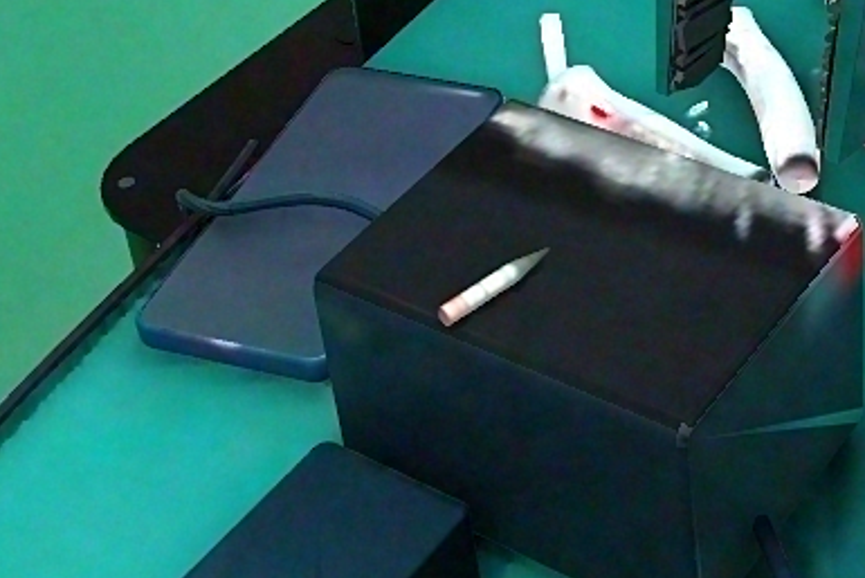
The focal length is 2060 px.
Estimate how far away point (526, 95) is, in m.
0.875
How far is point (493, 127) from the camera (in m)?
0.699
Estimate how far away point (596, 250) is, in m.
0.642
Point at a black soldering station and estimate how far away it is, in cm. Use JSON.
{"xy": [571, 421], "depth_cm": 60.1}
